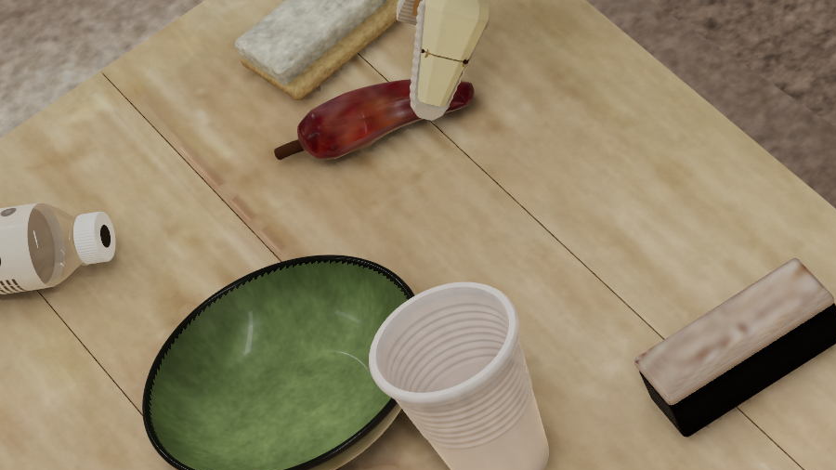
Tell me the distance between the camera and the green bowl @ (277, 391).
About 2.62m.
Can the hand, opened 0.07m, get around the white plastic cup @ (478, 376)? Yes or no?
No.
how long the white plastic cup @ (478, 376) is?
About 0.14m.
Along the viewing direction, how far away is the dark red pepper @ (338, 131)?
About 2.75m.
